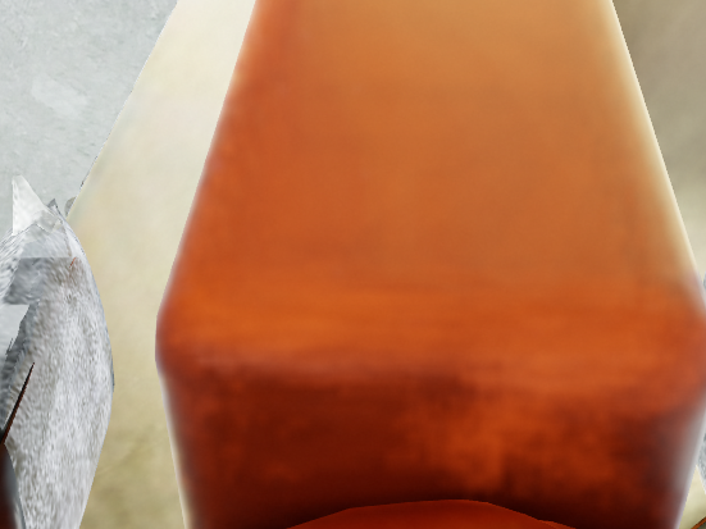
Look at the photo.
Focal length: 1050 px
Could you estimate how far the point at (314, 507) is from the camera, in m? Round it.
Approximately 0.11 meters.
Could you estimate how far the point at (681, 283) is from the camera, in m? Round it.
Approximately 0.10 meters.
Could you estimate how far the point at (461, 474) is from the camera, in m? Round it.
Approximately 0.10 meters.
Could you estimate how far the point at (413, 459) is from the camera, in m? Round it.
Approximately 0.10 meters.
